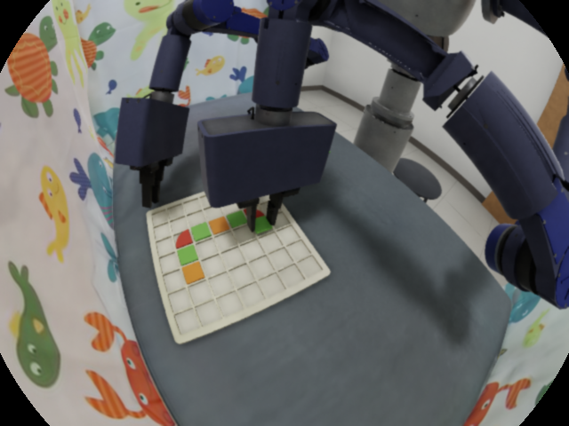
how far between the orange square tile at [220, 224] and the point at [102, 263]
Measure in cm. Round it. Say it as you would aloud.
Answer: Nineteen centimetres.
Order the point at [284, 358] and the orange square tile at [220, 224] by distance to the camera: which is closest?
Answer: The point at [284, 358].
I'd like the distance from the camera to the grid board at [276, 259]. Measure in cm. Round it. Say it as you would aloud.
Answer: Thirty centimetres.
